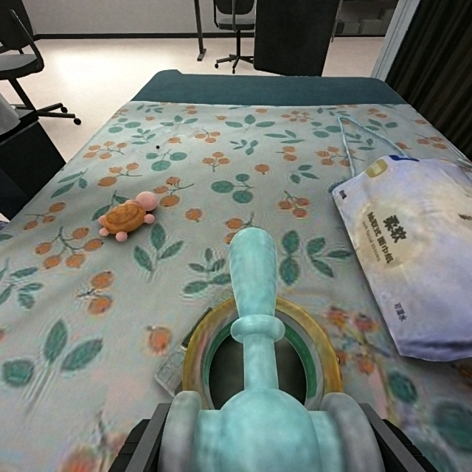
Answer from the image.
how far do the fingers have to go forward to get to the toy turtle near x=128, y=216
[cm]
about 18.7cm

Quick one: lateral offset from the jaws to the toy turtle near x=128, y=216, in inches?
5.8in to the left

